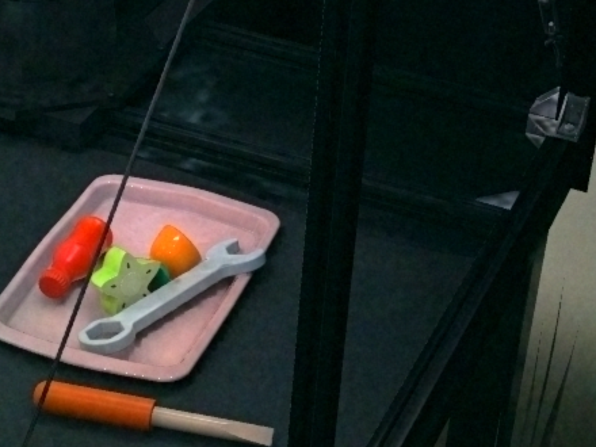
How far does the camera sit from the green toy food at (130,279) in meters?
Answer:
1.21
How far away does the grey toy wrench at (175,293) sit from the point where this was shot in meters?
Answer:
1.22
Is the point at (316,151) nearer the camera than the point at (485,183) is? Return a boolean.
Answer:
true
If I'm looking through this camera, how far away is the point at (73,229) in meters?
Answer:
1.30
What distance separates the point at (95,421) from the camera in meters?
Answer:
1.13
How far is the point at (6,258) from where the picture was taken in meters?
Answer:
1.27
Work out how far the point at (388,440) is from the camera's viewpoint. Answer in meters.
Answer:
1.12
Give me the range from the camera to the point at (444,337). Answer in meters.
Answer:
1.21
